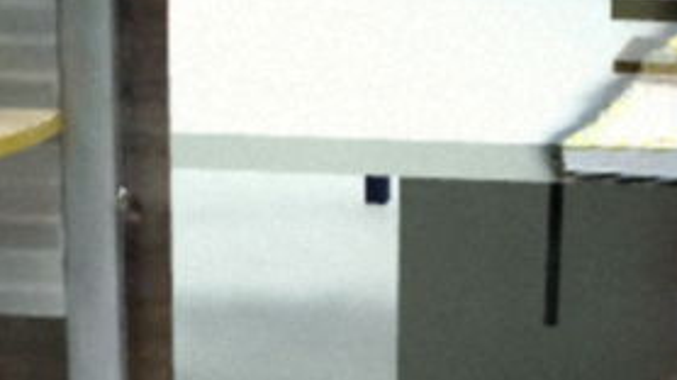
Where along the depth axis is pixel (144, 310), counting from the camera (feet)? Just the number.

5

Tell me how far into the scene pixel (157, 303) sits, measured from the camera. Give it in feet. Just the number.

5

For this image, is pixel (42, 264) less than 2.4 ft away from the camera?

No

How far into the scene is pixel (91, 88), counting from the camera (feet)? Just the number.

5

